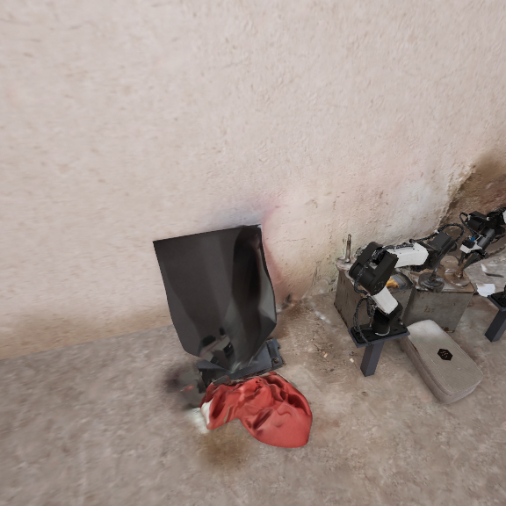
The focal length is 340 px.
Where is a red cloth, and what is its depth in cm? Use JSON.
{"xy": [286, 421], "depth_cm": 119.7}
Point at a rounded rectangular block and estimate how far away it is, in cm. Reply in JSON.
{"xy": [428, 357], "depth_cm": 134.0}
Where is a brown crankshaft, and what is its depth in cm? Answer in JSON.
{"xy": [458, 277], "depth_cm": 144.0}
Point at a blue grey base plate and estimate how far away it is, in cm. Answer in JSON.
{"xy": [269, 358], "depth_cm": 143.3}
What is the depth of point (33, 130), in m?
0.99
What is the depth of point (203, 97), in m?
1.06
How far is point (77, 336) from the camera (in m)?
1.49
